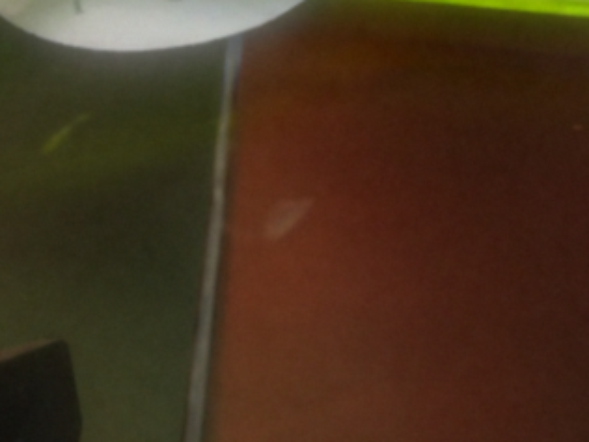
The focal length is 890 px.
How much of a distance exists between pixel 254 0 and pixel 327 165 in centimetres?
7.3

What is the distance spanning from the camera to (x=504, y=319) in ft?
0.616

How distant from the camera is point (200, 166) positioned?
0.229 metres

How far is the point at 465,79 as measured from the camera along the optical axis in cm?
24.5

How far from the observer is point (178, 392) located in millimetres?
184

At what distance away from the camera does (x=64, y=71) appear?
26.0 cm

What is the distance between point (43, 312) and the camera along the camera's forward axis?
20.1cm

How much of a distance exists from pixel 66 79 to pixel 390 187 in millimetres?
99

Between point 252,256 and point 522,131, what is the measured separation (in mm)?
79

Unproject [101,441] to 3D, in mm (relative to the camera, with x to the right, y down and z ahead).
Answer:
(-37, 42, 178)

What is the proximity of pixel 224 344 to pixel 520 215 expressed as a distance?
0.075 m

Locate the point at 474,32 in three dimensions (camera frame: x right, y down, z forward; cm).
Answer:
(5.3, -5.5, 25.9)

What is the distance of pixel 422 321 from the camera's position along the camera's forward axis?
7.46 inches

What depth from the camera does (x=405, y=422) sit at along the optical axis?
17.3cm

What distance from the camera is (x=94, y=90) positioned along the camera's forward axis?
0.254 m

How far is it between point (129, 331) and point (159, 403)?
20 millimetres

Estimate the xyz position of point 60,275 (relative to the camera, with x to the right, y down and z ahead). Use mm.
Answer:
(-51, 12, 208)
